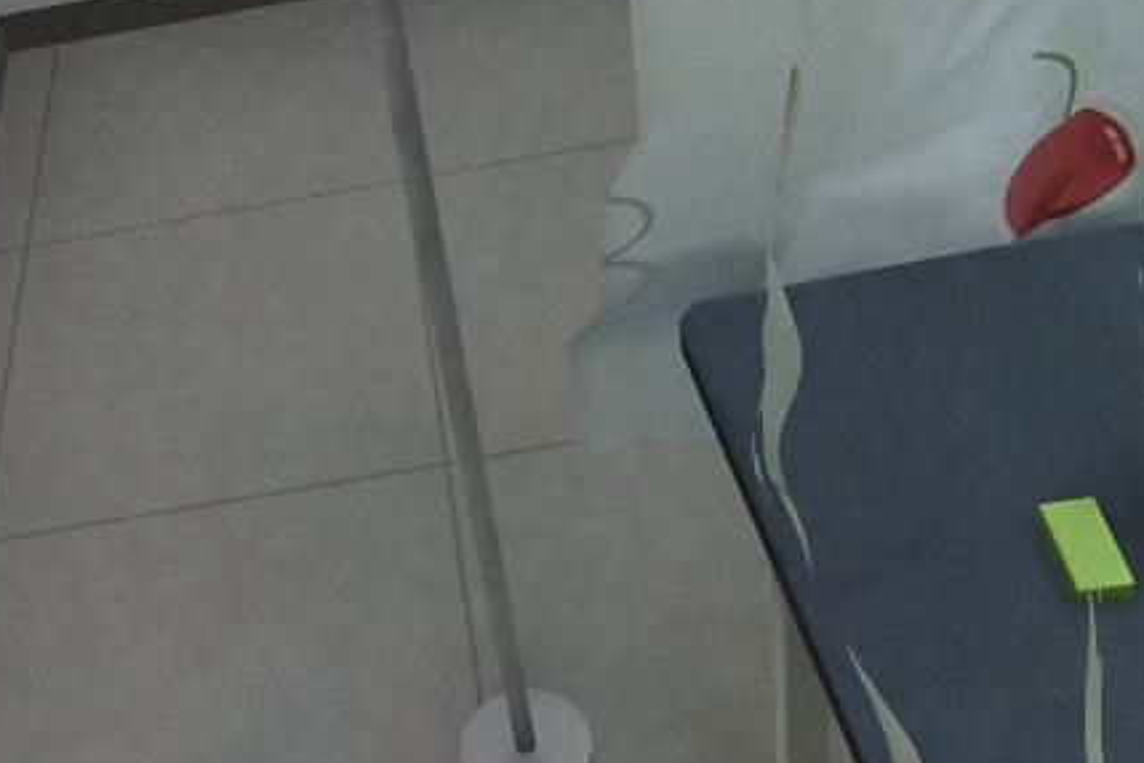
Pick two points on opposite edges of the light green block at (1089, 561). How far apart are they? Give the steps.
Real span ~ 6.3 cm
Opposite edges: (1062, 501), (1107, 600)
Span in pixels = sqrt((1107 - 1062)**2 + (600 - 501)**2) = 109 px
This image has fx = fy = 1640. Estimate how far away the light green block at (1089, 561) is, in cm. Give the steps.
Distance = focal length * real span / span in pixels = 1640 * 6.3 / 109 = 94.8 cm
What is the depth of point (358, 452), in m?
2.102
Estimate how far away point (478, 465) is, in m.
1.438
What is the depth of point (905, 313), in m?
1.094
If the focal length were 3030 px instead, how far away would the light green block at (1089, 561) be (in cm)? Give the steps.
Distance = focal length * real span / span in pixels = 3030 * 6.3 / 109 = 175.1 cm
